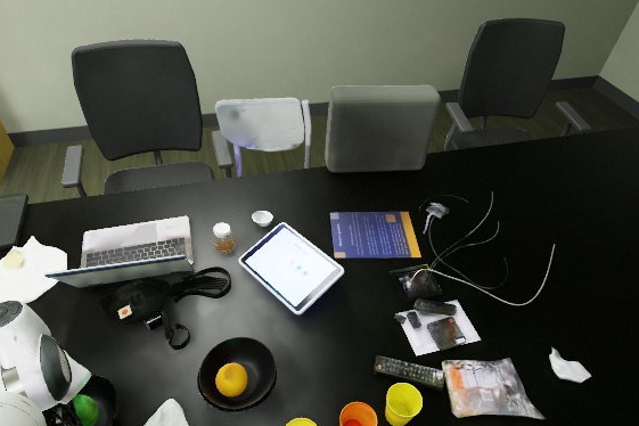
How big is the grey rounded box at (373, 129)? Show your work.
True span ~ 37.3 cm
Edge pixels: (327, 129), (433, 129)
Span in pixels = 433 - 327 = 106 px
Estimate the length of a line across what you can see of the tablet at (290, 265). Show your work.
True span ~ 18.3 cm
Edge pixels: (269, 290), (311, 243)
Span in pixels = sqrt((311 - 269)**2 + (290 - 243)**2) = 63 px
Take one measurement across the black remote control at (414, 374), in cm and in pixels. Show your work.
True span ~ 16.8 cm
Edge pixels: (374, 364), (443, 381)
Span in pixels = sqrt((443 - 374)**2 + (381 - 364)**2) = 71 px
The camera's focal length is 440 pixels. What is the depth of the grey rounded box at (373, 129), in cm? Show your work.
Distance = focal length * true span / span in pixels = 440 * 37.3 / 106 = 154.8 cm
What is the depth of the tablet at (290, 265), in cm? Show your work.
Distance = focal length * true span / span in pixels = 440 * 18.3 / 63 = 127.8 cm
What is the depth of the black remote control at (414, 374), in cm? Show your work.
Distance = focal length * true span / span in pixels = 440 * 16.8 / 71 = 104.1 cm
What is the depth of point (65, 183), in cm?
160.4
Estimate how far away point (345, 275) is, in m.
1.291
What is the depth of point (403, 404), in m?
1.020
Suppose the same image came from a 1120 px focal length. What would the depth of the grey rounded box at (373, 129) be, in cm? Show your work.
Distance = focal length * true span / span in pixels = 1120 * 37.3 / 106 = 394.1 cm
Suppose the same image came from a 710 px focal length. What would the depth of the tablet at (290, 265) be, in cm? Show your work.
Distance = focal length * true span / span in pixels = 710 * 18.3 / 63 = 206.2 cm
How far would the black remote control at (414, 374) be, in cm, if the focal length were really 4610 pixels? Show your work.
Distance = focal length * true span / span in pixels = 4610 * 16.8 / 71 = 1090.8 cm
